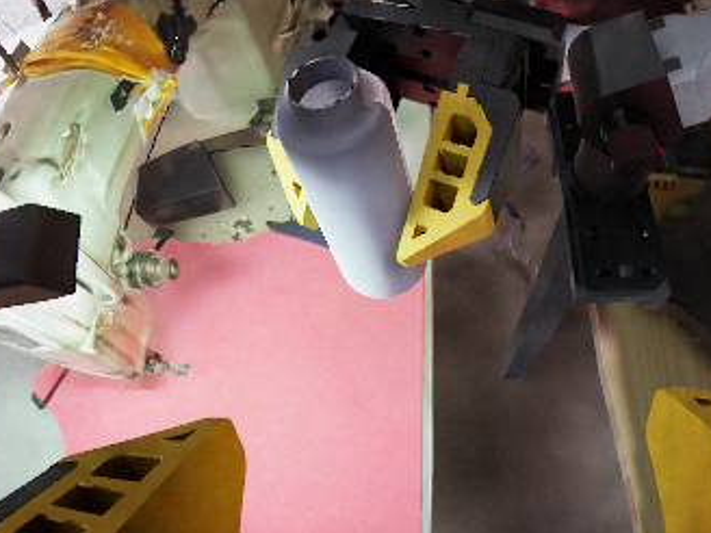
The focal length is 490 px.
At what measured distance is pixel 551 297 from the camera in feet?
1.841

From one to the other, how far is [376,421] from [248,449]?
3.76 inches

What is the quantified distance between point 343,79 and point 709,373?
73.2 cm

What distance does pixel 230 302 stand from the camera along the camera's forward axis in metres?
0.384

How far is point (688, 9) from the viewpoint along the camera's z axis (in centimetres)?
77.4

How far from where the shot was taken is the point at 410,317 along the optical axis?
1.158ft

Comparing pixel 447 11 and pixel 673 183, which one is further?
pixel 673 183

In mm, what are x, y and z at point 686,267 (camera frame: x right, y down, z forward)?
(458, 3, 576)

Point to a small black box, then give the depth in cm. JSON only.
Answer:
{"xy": [187, 189], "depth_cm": 40.4}

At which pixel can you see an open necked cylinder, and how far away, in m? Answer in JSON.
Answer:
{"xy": [360, 191], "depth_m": 0.144}

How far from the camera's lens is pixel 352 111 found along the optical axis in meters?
0.125

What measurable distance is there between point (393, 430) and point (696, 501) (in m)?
0.269

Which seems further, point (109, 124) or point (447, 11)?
point (109, 124)

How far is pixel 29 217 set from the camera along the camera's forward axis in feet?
0.360

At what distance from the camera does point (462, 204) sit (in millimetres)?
159

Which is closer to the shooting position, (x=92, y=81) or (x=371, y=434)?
(x=92, y=81)

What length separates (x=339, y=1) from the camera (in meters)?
0.178

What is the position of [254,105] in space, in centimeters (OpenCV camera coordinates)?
(-10.5, -16.2, 47.6)

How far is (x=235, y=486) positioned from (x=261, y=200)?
35.2 cm
